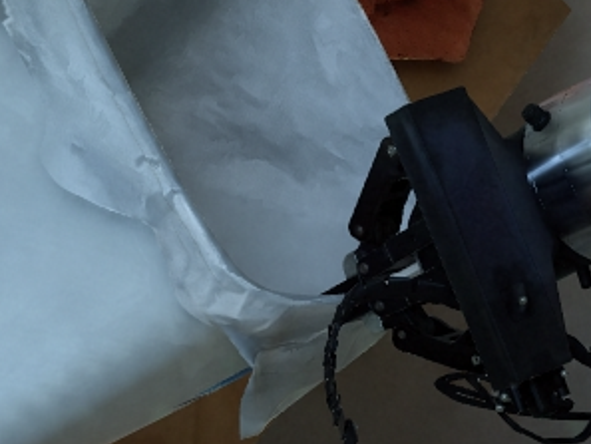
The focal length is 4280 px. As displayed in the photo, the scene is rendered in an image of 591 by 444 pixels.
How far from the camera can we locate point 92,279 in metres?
2.165

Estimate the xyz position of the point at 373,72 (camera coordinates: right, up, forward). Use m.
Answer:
(0.041, 0.079, 2.266)

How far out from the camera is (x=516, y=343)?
1.982 metres

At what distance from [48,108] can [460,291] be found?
0.899 feet

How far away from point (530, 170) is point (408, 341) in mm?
142

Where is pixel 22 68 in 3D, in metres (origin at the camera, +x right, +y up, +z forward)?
(-0.138, 0.078, 2.169)

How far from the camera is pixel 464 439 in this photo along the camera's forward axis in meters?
3.278

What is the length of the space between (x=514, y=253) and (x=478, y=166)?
45 mm

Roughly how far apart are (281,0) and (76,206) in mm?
202

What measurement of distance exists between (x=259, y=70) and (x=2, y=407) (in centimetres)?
23.3

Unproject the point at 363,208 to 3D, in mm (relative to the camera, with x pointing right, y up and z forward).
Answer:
(34, 7, 2134)

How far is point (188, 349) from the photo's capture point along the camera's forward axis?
7.083 feet

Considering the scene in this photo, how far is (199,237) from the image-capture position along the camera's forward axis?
2104 millimetres

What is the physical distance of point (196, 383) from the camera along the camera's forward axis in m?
2.217

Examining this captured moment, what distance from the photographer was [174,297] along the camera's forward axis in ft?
6.996

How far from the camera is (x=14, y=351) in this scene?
7.279 feet

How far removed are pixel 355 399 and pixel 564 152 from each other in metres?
1.303

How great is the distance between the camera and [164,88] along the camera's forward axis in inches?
92.31
